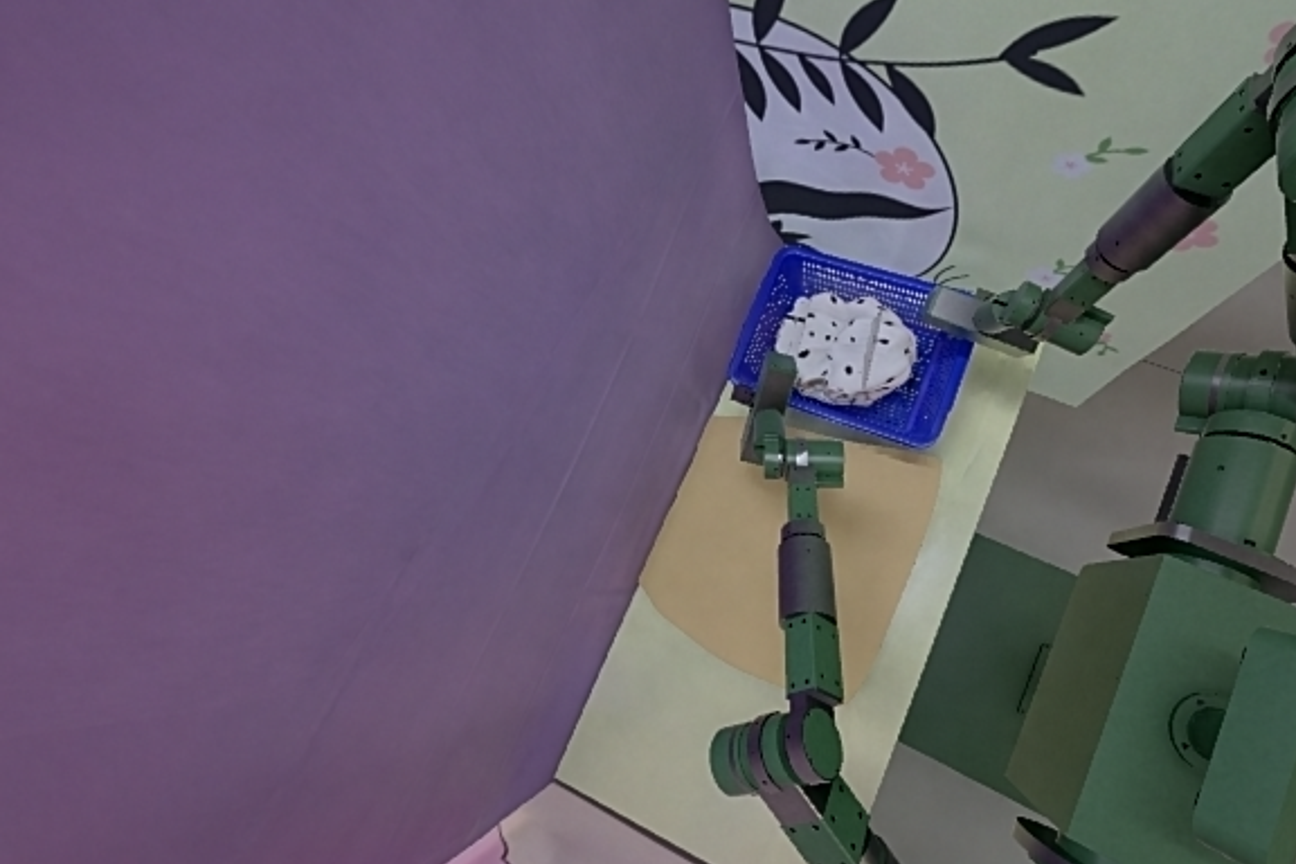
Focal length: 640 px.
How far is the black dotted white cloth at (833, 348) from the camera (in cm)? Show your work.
Actual size ~ 22.4 cm
Endpoints: (776, 342), (915, 357)
Apparent size = sqrt((915 - 776)**2 + (357 - 342)**2) = 140 px
Distance = focal length * actual size / apparent size = 640 * 22.4 / 140 = 102.4 cm
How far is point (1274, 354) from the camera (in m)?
0.678
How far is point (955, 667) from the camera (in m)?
1.454
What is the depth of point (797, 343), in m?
1.055
